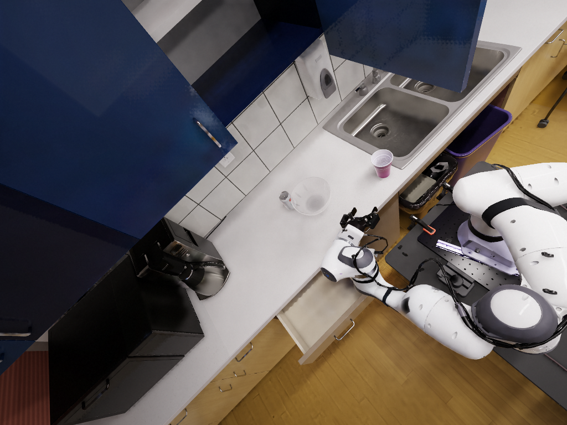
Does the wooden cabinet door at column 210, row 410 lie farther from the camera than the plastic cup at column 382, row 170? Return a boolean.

true

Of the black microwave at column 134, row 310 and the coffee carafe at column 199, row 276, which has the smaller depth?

black microwave

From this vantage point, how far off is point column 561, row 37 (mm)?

1393

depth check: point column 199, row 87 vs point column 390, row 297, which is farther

point column 199, row 87

